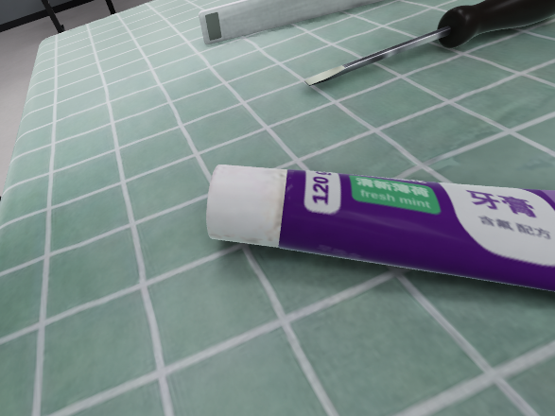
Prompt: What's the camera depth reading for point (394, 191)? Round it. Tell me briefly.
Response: Close to 12 centimeters.

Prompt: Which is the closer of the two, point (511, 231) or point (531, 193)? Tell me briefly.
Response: That's point (511, 231).

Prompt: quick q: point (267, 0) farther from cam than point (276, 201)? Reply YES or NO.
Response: YES

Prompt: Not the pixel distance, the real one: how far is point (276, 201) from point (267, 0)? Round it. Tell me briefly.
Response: It comes to 27 centimeters.

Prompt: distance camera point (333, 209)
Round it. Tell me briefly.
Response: The depth is 11 centimeters.

